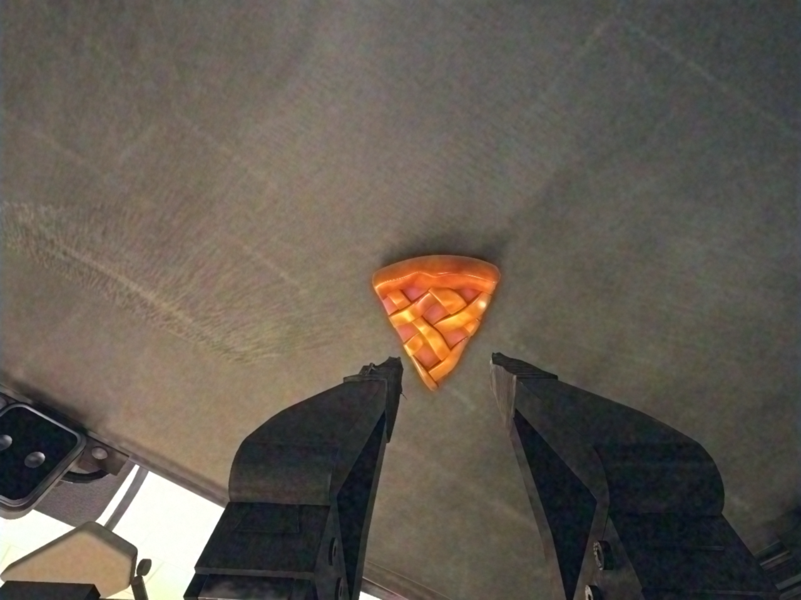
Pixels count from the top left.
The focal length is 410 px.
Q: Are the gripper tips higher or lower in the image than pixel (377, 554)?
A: higher
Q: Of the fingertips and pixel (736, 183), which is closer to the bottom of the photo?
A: the fingertips
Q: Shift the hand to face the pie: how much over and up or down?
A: 6 millimetres left, then 13 millimetres up
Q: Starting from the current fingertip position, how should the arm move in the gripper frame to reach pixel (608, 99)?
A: 62 millimetres right, then 88 millimetres up, then 56 millimetres forward
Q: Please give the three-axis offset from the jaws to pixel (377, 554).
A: 37 millimetres left, then 206 millimetres down, then 57 millimetres forward
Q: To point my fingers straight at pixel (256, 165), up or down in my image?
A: up
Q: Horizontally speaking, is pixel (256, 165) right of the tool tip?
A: no
